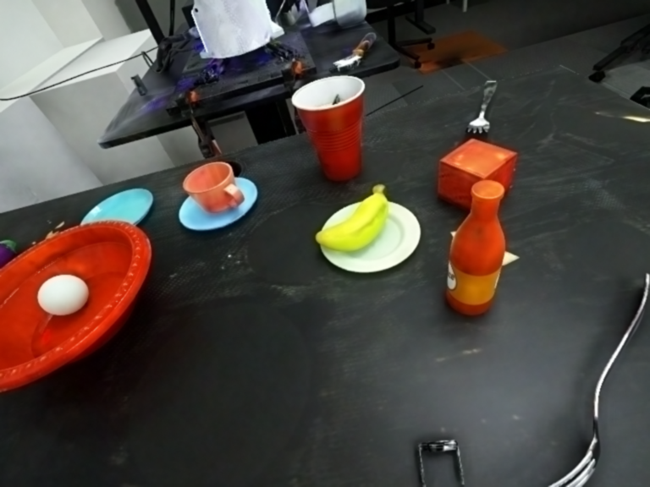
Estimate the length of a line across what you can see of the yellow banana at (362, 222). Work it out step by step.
Physical span ≈ 7.2 cm
Endpoints: (330, 249), (387, 202)
Span in the image = √((387 - 330)² + (249 - 202)²) = 74 px
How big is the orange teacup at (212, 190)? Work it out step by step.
Physical span ≈ 6.5 cm
Endpoints: (202, 165), (222, 212)
Span in the image = √((222 - 202)² + (212 - 165)²) = 51 px
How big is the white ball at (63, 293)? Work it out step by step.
Physical span ≈ 3.9 cm
Endpoints: (63, 274), (63, 315)
Span in the image = 315 - 274 = 41 px
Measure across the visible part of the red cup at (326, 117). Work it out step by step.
Physical span ≈ 10.8 cm
Endpoints: (324, 174), (328, 77)
Span in the image = √((328 - 324)² + (174 - 77)²) = 97 px
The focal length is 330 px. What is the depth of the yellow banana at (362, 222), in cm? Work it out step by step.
Depth = focal length × physical span / span in the image = 330 × 7.2 / 74 = 32.1 cm
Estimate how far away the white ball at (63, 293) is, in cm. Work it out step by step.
Depth = focal length × physical span / span in the image = 330 × 3.9 / 41 = 31.4 cm
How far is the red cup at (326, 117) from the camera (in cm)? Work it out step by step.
Depth = focal length × physical span / span in the image = 330 × 10.8 / 97 = 36.7 cm
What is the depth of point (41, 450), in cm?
24.9
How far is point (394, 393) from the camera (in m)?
0.225
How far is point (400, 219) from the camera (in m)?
0.329
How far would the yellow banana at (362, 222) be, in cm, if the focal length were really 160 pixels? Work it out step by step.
Depth = focal length × physical span / span in the image = 160 × 7.2 / 74 = 15.6 cm
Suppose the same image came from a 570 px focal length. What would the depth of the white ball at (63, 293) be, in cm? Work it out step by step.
Depth = focal length × physical span / span in the image = 570 × 3.9 / 41 = 54.2 cm
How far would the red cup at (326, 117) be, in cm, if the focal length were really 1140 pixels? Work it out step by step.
Depth = focal length × physical span / span in the image = 1140 × 10.8 / 97 = 126.9 cm
